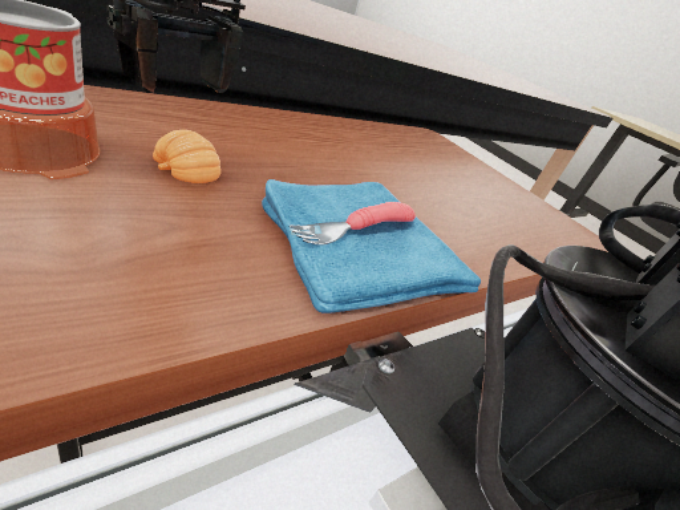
The camera sees the orange pumpkin at (x=175, y=146) at a depth of 318 mm.
Of the red handled fork at (x=361, y=214) and the blue folded cloth at (x=339, y=286), the camera is closer to the blue folded cloth.
A string stretched from the orange pumpkin at (x=175, y=146) to the blue folded cloth at (x=339, y=286) would measure 182 mm.
The camera is separated from the orange pot at (x=44, y=137) by 265 mm.
